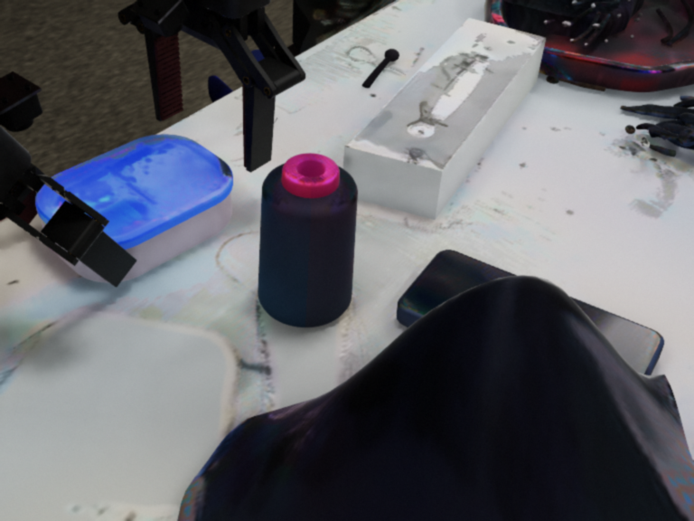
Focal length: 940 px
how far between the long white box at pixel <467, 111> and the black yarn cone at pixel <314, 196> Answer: 0.233 m
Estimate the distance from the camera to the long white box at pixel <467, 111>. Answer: 0.756 m
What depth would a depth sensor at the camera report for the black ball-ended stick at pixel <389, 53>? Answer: 0.898 m
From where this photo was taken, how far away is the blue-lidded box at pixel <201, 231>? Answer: 0.674 m
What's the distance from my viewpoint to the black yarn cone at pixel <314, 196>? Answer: 0.571 m
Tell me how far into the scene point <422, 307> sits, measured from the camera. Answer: 0.624 m
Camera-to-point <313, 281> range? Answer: 0.598 m
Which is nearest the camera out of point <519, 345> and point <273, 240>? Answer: point <519, 345>
